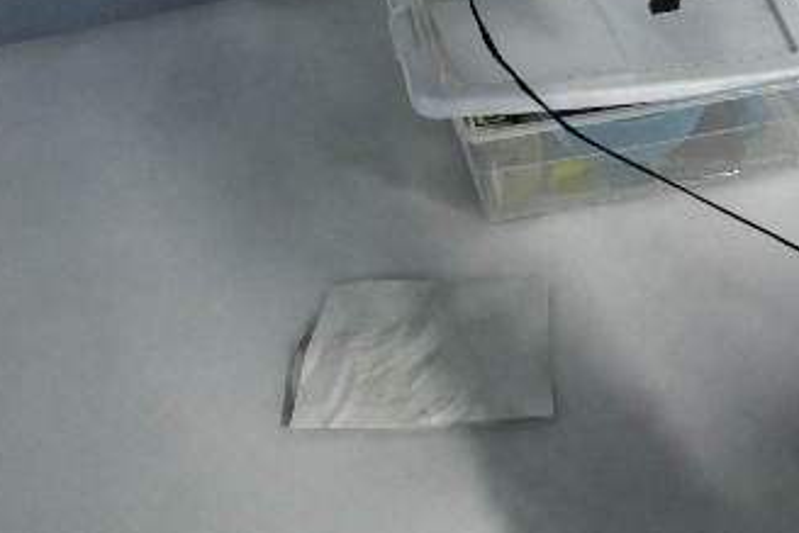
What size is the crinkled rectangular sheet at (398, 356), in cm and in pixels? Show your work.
Physical span ≈ 18.2 cm
Opposite edges: (295, 358), (547, 355)
Apparent span = √((547 - 295)² + (358 - 355)²) = 252 px
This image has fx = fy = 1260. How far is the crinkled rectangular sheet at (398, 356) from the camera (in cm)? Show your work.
Depth = focal length · physical span / apparent span = 1260 · 18.2 / 252 = 91.0 cm
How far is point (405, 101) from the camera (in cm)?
112.1
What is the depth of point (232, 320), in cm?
93.4
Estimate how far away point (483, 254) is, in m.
0.99
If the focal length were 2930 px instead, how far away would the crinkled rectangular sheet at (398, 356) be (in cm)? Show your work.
Depth = focal length · physical span / apparent span = 2930 · 18.2 / 252 = 211.6 cm
